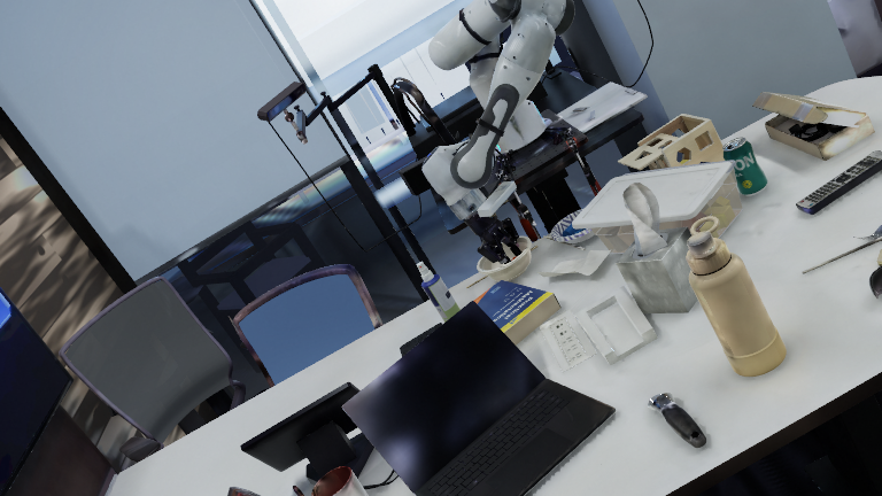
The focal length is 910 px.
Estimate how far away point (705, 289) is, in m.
1.447
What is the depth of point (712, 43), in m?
3.366
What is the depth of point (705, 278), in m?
1.444
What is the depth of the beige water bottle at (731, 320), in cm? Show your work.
Physical size ≈ 8.9 cm
Edge pixels: (713, 330), (763, 304)
Size in the image = √((763 - 713)² + (330 - 304)²) = 56 px
Depth = focal length × physical size / size in the image = 910 × 8.9 / 56 = 144.6 cm
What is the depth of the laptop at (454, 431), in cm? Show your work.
Physical size ≈ 34.2 cm
Edge pixels: (400, 477), (535, 365)
Size in the image = √((535 - 400)² + (477 - 365)²) = 175 px
Depth = focal length × physical size / size in the image = 910 × 34.2 / 175 = 177.8 cm
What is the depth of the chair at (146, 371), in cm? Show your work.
Physical size ≈ 42.8 cm
Edge pixels: (103, 400), (211, 331)
Size in the image = √((211 - 103)² + (400 - 331)²) = 128 px
Depth = focal length × physical size / size in the image = 910 × 42.8 / 128 = 304.3 cm
